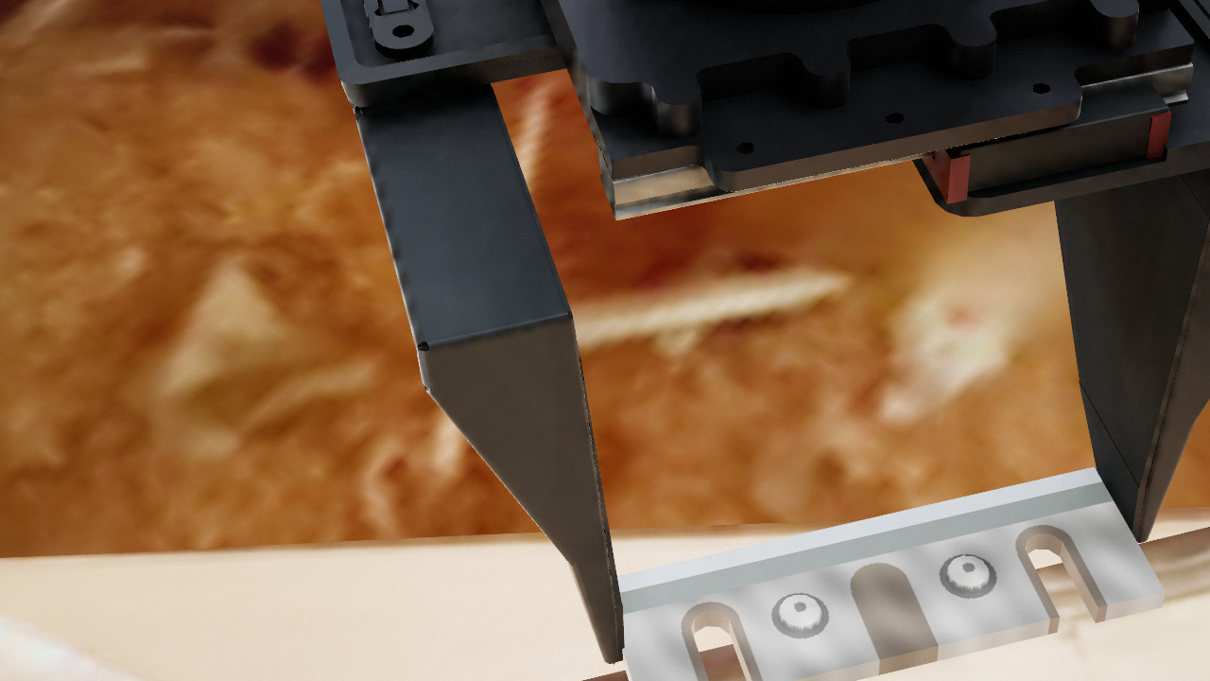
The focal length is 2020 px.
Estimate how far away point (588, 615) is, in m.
0.31
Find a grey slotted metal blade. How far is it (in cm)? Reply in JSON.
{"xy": [922, 567], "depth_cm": 32.5}
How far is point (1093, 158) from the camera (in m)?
0.27
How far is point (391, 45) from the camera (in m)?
0.30
